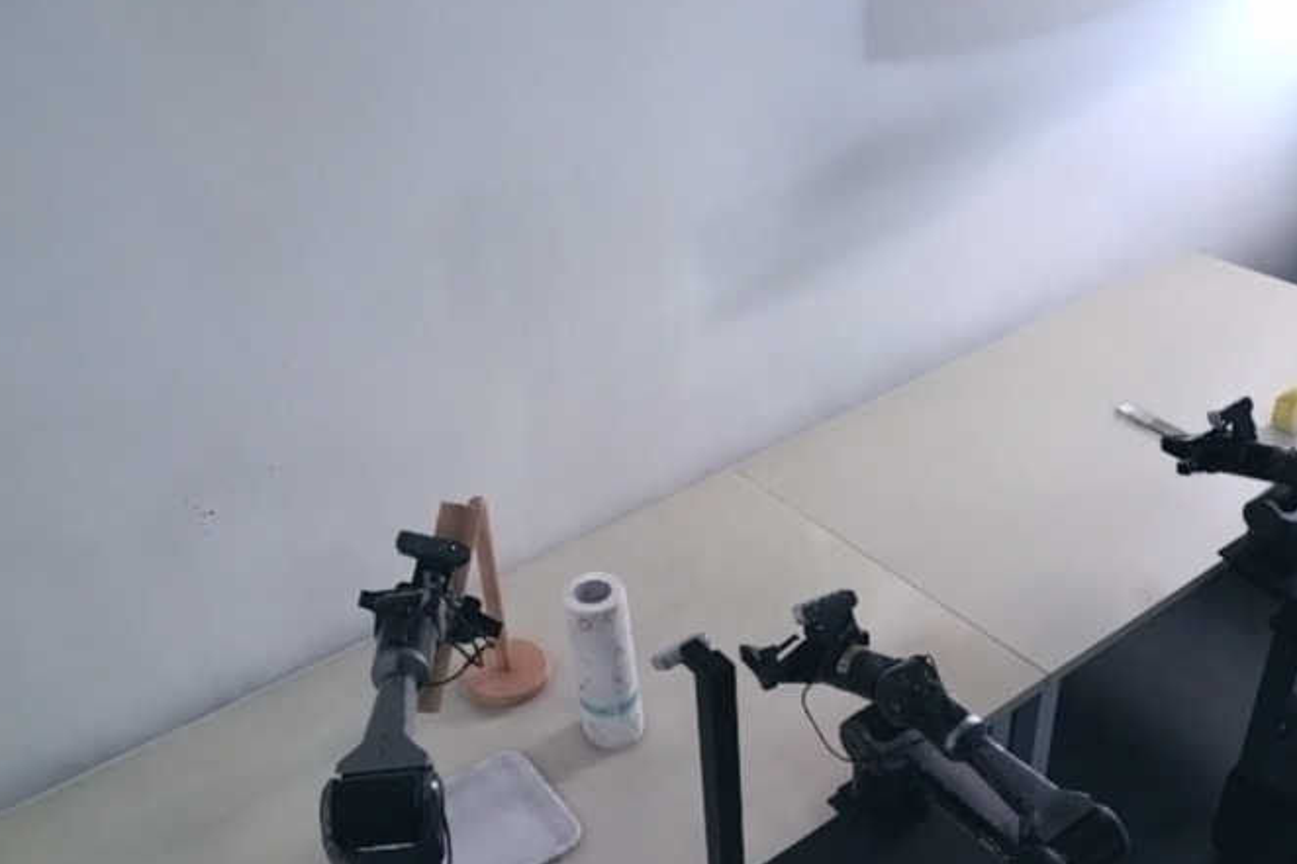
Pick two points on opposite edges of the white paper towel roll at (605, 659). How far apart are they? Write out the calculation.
Actual size ≈ 8.0 cm
Opposite edges: (574, 665), (634, 655)
Size in pixels = √((634 − 574)² + (665 − 655)²) = 61 px
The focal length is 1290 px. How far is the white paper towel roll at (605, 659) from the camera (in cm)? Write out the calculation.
Depth = focal length × actual size / size in pixels = 1290 × 8.0 / 61 = 169.2 cm
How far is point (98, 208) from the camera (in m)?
1.469
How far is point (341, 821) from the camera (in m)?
1.066
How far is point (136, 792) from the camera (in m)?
1.743
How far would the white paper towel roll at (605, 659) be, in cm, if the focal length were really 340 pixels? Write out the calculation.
Depth = focal length × actual size / size in pixels = 340 × 8.0 / 61 = 44.6 cm
